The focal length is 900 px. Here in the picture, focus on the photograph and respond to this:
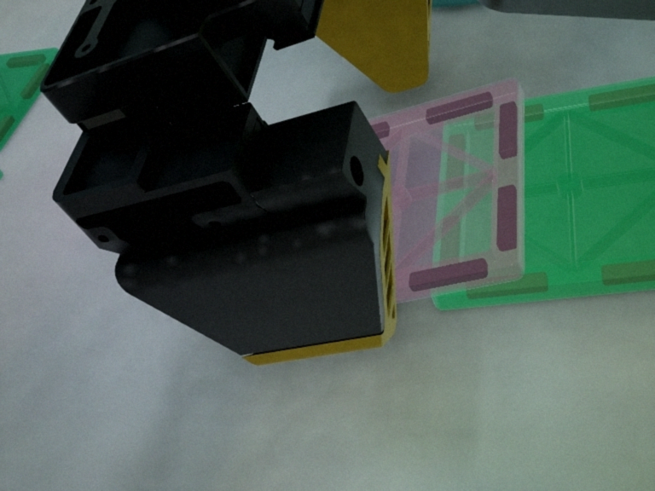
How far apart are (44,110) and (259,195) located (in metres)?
0.249

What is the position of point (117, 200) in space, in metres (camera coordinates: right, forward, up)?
(-0.042, 0.179, 0.009)

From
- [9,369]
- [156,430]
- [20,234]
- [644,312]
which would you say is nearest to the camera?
[644,312]

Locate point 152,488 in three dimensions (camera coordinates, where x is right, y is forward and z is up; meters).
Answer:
(-0.046, 0.236, -0.064)

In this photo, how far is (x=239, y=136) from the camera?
0.173 meters

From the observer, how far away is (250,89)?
17.9cm

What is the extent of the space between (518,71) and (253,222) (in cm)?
15.0

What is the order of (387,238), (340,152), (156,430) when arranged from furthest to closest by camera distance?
(156,430) → (387,238) → (340,152)

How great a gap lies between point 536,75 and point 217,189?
150mm

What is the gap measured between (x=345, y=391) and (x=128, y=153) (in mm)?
88

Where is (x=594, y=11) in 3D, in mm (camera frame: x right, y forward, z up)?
(52, 173, 45)

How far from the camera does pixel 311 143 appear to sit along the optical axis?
0.172 meters

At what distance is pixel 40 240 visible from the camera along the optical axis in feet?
1.072

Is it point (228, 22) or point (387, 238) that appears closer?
point (228, 22)

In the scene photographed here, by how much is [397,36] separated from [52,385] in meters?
0.152

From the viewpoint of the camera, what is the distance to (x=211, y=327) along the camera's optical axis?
20.1 centimetres

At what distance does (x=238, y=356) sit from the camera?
0.841 ft

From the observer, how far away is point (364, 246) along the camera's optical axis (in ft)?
0.559

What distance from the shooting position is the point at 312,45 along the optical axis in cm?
35.0

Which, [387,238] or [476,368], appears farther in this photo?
[476,368]

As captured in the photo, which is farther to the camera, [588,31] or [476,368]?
[588,31]

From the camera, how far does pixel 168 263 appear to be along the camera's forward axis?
18.8 centimetres

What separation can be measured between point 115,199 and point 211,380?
0.090 metres
